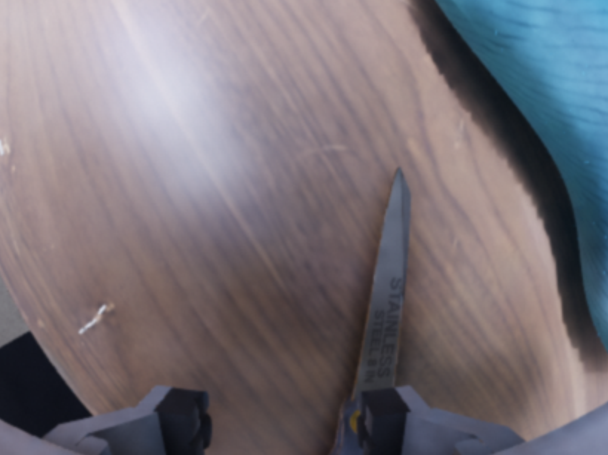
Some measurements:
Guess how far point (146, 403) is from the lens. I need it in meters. Its depth is about 0.064 meters.
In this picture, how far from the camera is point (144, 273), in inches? I'd say 4.1 inches.
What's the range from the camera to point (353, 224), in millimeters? Roughly 113 millimeters from the viewpoint.
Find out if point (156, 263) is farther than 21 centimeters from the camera No.
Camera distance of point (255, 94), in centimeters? Approximately 10.5 centimeters.
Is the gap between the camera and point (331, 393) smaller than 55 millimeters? No.
